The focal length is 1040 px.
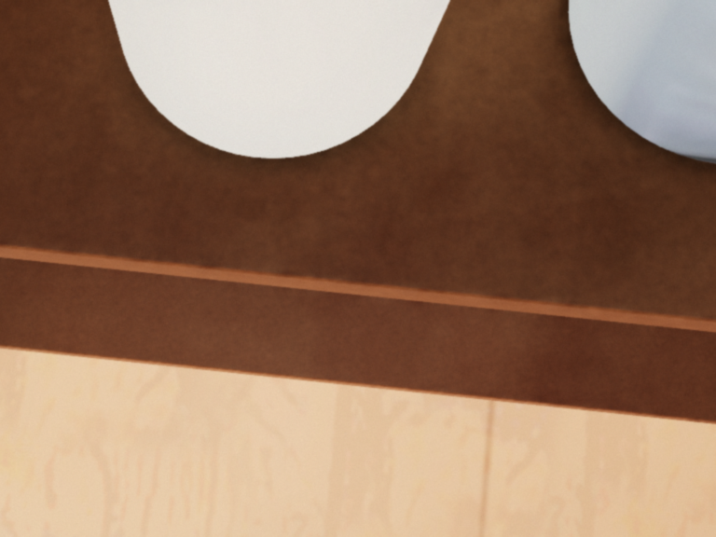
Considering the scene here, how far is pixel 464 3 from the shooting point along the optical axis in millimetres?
337

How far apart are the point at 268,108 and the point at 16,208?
9.7 centimetres

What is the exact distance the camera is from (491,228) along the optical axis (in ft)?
1.060

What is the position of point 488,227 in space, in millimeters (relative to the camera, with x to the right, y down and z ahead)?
(41, -13, 323)

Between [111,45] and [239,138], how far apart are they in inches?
2.43

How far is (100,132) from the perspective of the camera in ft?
1.071

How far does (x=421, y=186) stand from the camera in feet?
1.067

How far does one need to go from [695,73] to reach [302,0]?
5.14 inches

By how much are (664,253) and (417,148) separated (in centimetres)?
8.3

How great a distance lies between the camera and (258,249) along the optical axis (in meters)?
0.321

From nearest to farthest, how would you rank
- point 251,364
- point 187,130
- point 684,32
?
point 684,32 < point 187,130 < point 251,364

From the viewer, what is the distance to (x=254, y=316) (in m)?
0.709

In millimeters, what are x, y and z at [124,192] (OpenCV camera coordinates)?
(-73, -24, 323)

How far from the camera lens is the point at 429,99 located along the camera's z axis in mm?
331

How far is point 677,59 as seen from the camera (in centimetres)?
29.0

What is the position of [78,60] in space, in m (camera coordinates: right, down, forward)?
(-0.089, -0.067, 0.331)

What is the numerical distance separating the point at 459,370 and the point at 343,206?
1.308 feet

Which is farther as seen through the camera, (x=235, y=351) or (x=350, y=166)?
(x=235, y=351)

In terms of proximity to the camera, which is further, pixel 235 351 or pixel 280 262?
pixel 235 351

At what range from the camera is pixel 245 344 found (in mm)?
706

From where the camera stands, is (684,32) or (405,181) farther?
(405,181)

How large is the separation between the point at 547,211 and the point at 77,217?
5.75 inches

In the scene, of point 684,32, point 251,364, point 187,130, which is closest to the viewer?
point 684,32
